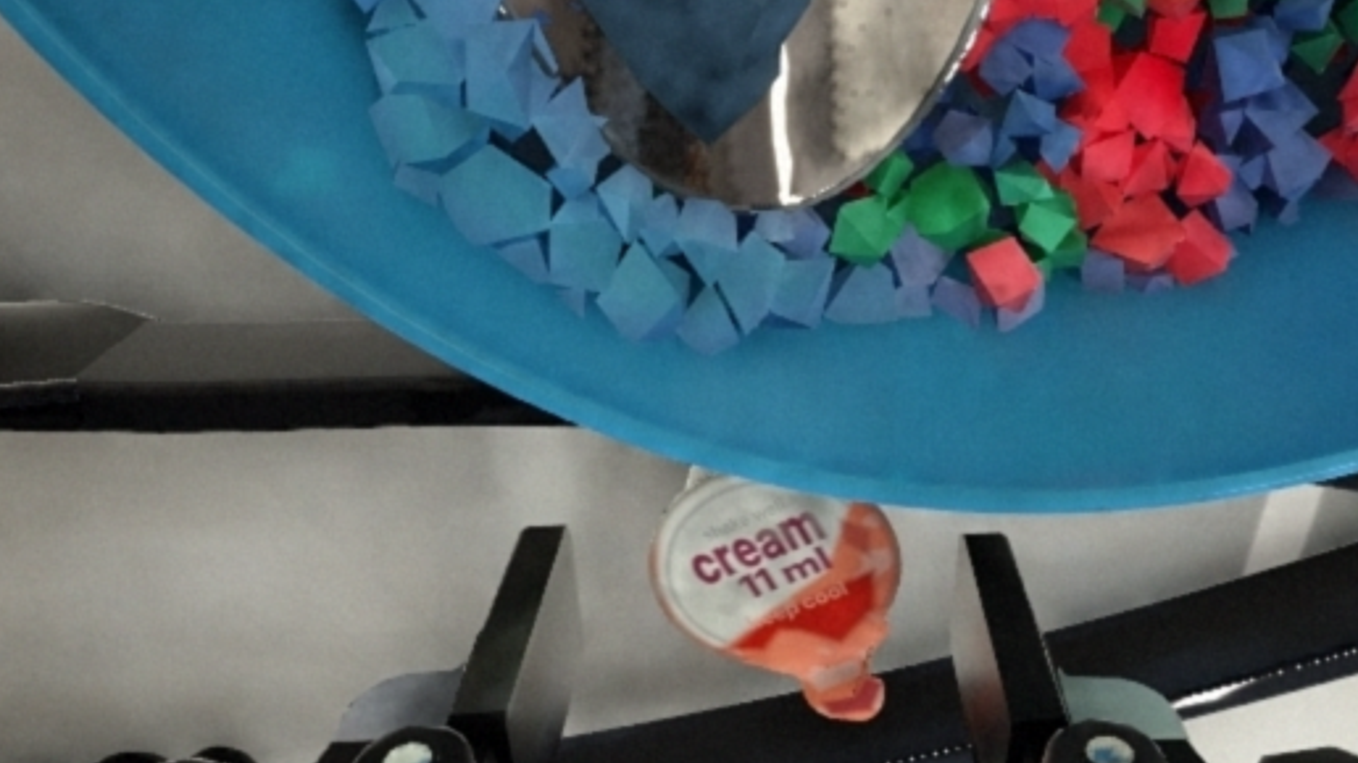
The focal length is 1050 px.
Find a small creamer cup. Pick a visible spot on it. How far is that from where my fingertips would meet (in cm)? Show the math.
Where the fingertips would meet: pixel (770, 571), depth ≈ 14.8 cm
Small creamer cup: pixel (725, 553), depth ≈ 14.2 cm
Forward = object depth - fingertip depth = 14.2 - 14.8 = -0.6 cm
Right of the fingertips ≈ -0.6 cm
Down from the fingertips ≈ -0.3 cm
Straight-line distance = sqrt(forward^2 + right^2 + down^2) = sqrt((-0.6)^2 + (-0.6)^2 + (-0.3)^2) = 0.9 cm
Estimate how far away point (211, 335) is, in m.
0.139
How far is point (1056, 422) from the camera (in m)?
0.095
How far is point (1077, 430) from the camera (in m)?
0.094
